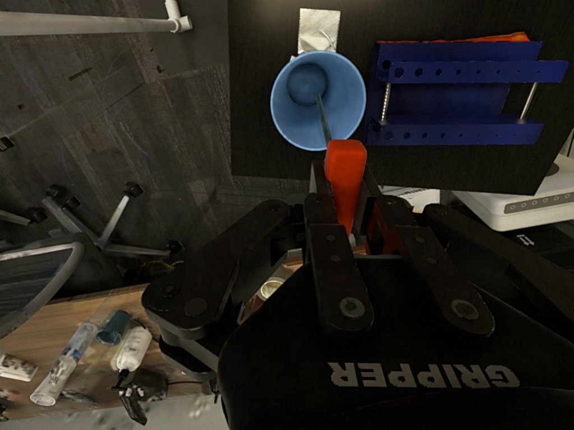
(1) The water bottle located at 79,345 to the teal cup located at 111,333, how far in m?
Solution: 0.101m
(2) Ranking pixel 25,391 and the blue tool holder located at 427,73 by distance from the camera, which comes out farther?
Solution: Pixel 25,391
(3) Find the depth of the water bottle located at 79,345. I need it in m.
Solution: 0.966m
